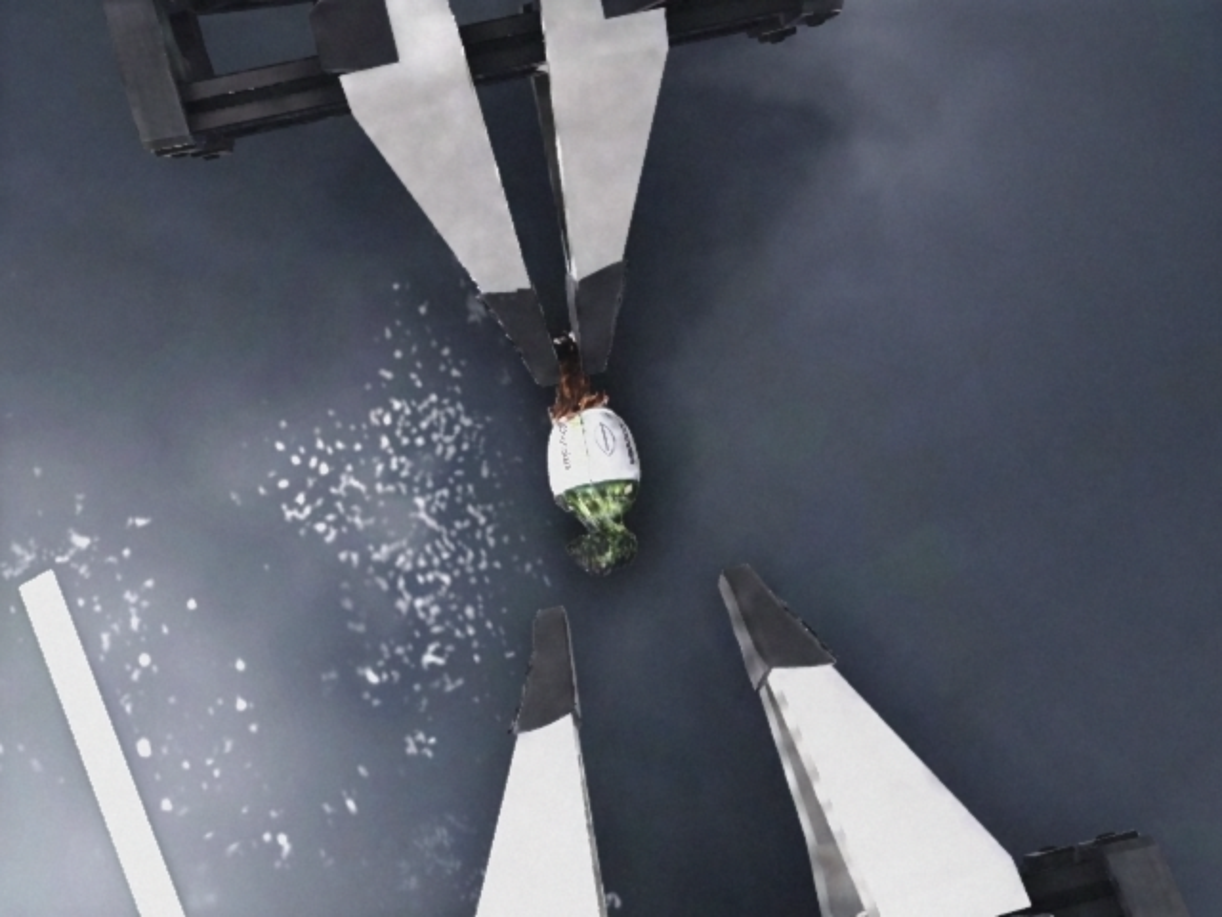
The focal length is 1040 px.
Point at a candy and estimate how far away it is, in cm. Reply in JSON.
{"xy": [602, 537], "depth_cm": 24.3}
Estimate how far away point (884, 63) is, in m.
0.306
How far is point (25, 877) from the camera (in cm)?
24.5
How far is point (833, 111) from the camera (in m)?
0.301
